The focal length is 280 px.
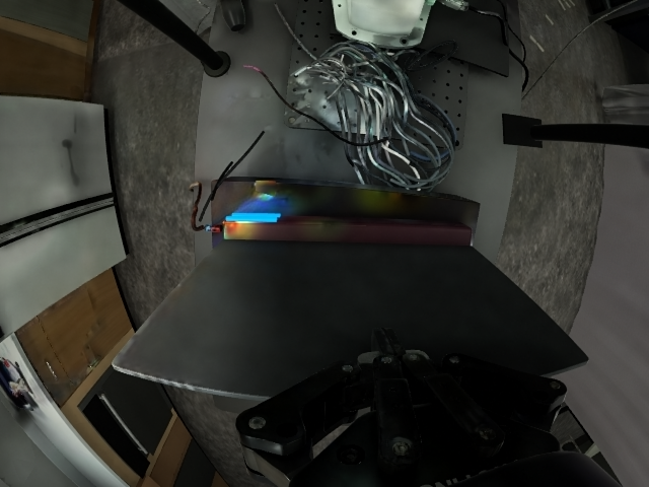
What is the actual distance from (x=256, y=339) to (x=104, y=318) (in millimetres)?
1578

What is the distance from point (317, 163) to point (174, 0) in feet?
3.302

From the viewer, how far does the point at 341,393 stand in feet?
0.350

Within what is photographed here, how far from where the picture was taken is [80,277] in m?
0.917

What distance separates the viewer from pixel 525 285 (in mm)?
1423

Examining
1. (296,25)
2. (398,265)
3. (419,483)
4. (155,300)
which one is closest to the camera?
(419,483)

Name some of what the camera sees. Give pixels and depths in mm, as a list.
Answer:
- black cylinder (232,14): 341 mm

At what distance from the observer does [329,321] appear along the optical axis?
0.198m

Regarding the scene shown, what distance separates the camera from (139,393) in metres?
1.300

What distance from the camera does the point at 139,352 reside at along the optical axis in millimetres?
148

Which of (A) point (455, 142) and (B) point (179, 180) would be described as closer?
(A) point (455, 142)

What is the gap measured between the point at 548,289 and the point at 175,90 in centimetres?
248.9

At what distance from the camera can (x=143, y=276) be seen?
1.415 meters

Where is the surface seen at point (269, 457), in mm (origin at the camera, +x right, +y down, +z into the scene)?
(-17, 64, 66)

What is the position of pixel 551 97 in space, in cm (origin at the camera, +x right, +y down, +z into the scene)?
(128.8, -82.7, 106.6)

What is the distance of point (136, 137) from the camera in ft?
3.832

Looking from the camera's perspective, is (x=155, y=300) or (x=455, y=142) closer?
(x=455, y=142)

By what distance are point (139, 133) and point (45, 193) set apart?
605mm
